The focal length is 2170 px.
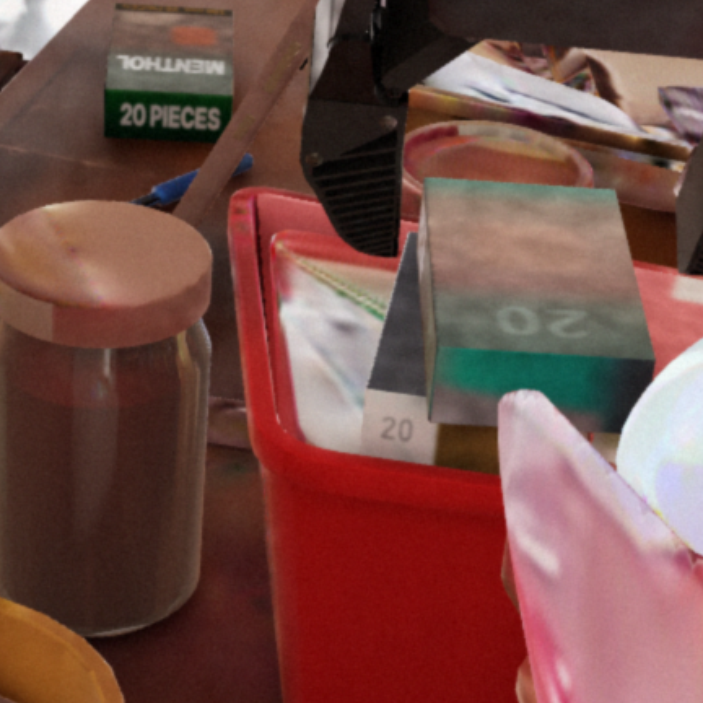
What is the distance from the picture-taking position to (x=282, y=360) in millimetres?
614

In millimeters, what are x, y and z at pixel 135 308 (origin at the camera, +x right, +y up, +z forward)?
(-58, 12, 587)

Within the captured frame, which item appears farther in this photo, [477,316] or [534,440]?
[477,316]

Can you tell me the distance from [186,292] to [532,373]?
12.0 cm

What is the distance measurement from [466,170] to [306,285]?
0.083m

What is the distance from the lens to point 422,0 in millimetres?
469

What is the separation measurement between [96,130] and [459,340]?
455mm

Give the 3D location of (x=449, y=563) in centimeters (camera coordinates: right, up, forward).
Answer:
(2.5, -5.4, 55.6)

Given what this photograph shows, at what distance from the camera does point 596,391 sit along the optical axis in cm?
52.1

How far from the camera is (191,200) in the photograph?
2.552 feet

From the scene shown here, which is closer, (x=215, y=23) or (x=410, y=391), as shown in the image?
(x=410, y=391)

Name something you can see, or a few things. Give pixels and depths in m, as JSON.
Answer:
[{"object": "menthol cigarette pack", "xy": [194, 54], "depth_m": 0.961}]

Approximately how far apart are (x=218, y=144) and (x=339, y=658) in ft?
0.798

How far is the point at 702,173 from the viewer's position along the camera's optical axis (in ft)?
1.705

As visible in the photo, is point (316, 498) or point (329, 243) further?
point (329, 243)

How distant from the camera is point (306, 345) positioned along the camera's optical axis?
0.597 m

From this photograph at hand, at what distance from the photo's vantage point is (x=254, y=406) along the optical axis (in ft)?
1.828

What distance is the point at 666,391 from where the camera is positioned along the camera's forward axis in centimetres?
39.9
